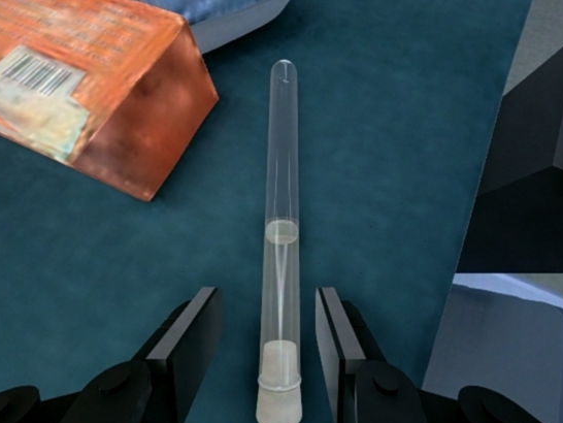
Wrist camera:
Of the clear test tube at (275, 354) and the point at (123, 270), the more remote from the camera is the point at (123, 270).
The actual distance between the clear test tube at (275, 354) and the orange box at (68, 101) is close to 13.9 cm.
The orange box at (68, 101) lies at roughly 9.3 cm from the camera.
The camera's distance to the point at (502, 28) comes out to 16.8 cm.
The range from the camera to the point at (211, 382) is 10.8 cm.
